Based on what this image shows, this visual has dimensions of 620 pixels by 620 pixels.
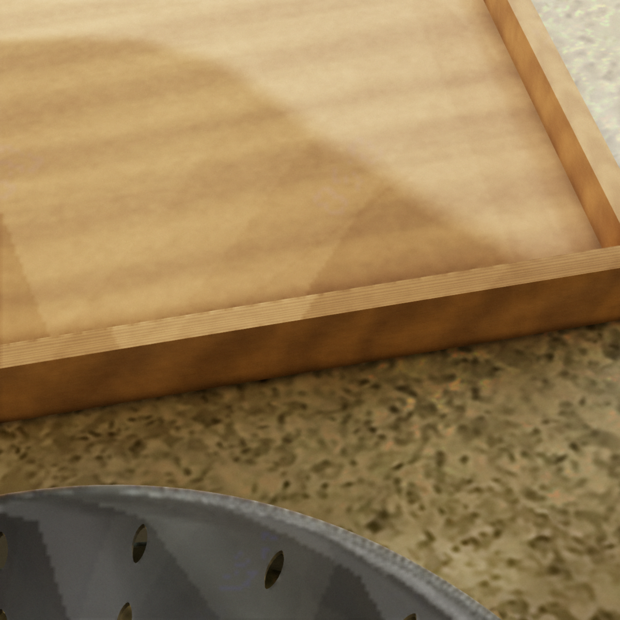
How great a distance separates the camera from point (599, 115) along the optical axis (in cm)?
36.8

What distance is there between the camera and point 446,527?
27.1cm

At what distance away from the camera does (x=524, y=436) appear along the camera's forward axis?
0.288m

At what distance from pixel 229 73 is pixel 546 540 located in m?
0.202

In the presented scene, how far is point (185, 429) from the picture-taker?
29.2 centimetres

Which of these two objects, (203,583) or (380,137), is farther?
(380,137)

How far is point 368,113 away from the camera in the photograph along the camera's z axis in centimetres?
36.1

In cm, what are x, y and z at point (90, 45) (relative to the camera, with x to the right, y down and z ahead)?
(-8.2, -9.9, 38.9)

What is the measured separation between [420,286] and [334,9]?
15.5cm

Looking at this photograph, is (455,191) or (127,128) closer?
(455,191)

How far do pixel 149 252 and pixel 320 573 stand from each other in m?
0.168

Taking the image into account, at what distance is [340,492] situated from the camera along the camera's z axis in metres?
0.279

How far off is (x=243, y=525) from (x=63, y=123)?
0.220 m

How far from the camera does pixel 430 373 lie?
0.302 metres

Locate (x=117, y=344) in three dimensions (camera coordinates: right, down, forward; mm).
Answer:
(-52, 9, 280)

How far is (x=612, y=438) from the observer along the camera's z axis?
0.939 feet

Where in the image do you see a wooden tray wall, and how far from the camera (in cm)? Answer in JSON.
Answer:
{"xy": [118, 361], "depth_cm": 28.3}

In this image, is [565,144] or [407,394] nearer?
[407,394]
